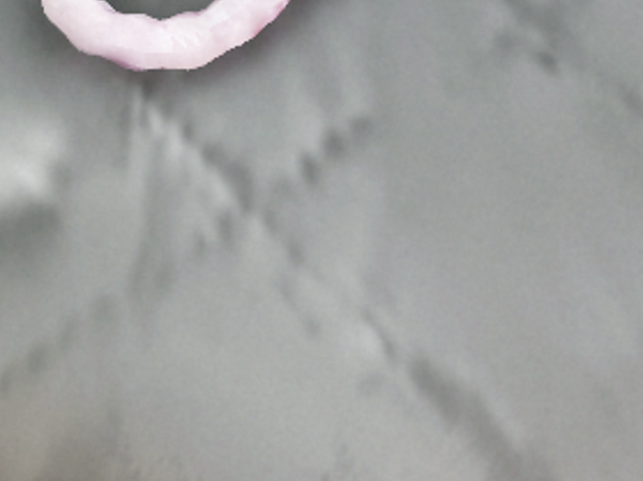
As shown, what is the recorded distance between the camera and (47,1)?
0.553ft

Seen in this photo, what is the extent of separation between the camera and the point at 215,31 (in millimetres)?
166

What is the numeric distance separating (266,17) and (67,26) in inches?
1.19

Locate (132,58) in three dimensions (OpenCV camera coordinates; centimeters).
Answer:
(-2.8, -2.7, 16.6)

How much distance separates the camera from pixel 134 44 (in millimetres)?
165

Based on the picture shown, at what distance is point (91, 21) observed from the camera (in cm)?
16.6

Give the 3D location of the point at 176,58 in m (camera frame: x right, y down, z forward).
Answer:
(-0.022, -0.027, 0.167)

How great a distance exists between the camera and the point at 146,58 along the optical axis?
0.544ft

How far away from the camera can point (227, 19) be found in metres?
0.167

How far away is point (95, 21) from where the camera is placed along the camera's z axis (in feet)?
0.544

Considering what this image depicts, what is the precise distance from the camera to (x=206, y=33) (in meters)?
0.166
